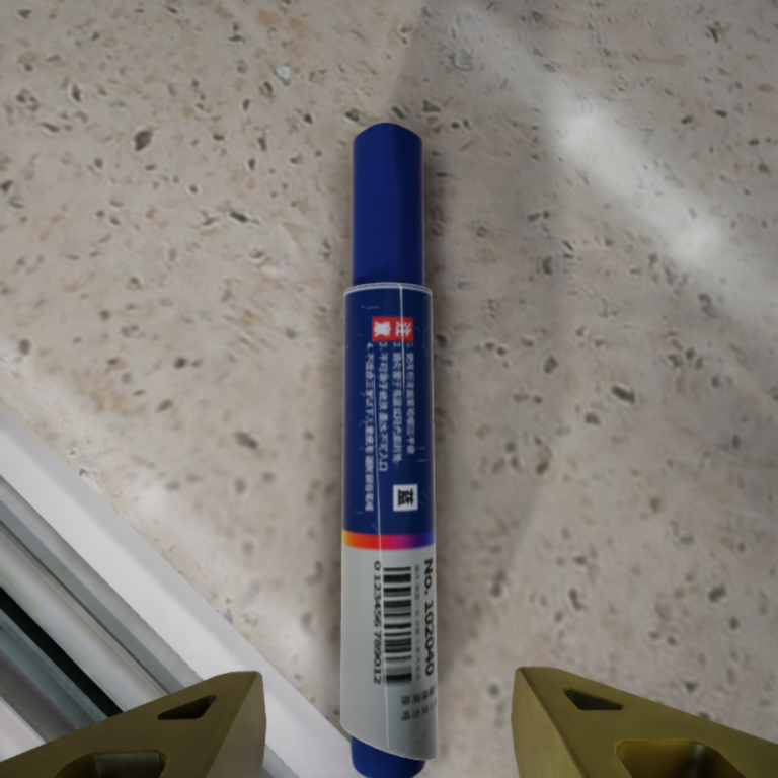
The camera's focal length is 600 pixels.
- gripper-frame in-plane TCP move to the blue marker pen @ <403, 706> (centimeters; positive means right and down): [0, 2]
- jaws-to-point at <769, 157> translation (centimeters; count right and down and forward as positive): [9, -8, 8]
- side shift to align with the point at <72, 553> (centimeters; use signs: + is right): -8
- planar fingertip move to the point at <317, 49> (centimeters; count right and down as positive): [-2, -10]
